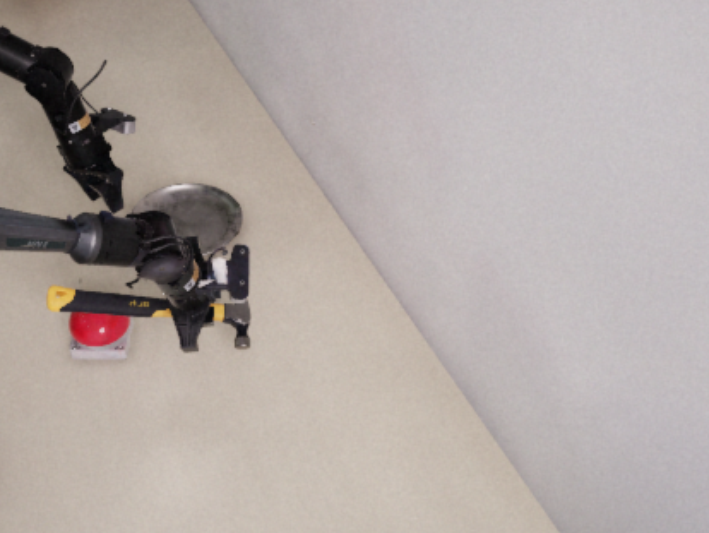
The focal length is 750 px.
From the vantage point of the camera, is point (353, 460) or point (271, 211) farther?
point (271, 211)

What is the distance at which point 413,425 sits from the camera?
1.095 meters

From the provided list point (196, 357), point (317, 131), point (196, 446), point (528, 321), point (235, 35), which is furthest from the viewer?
point (235, 35)

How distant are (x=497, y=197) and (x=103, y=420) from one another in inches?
24.72

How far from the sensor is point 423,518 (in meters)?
0.993

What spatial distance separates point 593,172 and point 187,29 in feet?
4.541

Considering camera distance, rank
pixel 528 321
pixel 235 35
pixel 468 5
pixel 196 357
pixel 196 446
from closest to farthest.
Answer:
pixel 468 5
pixel 528 321
pixel 196 446
pixel 196 357
pixel 235 35

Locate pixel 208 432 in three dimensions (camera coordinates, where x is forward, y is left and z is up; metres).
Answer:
(1.063, 0.208, -0.236)

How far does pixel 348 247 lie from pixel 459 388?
34.7cm

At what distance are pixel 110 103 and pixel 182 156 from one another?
0.821 feet

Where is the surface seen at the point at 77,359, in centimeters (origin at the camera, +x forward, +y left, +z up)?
(113.7, 42.0, -14.0)

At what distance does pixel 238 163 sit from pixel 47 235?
2.491 feet

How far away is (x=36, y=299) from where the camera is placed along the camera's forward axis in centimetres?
121.9

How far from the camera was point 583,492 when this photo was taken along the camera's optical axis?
91.8 centimetres

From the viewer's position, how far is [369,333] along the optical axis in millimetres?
1216

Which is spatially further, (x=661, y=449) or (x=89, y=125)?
(x=89, y=125)

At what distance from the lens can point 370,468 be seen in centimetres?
104.0

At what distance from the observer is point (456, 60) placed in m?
0.921

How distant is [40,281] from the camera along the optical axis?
4.089 feet

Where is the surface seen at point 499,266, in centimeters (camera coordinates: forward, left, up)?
(95.6, -18.3, 0.0)

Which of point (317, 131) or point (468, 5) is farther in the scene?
point (317, 131)

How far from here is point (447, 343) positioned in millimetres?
1146

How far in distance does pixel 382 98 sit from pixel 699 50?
0.576m
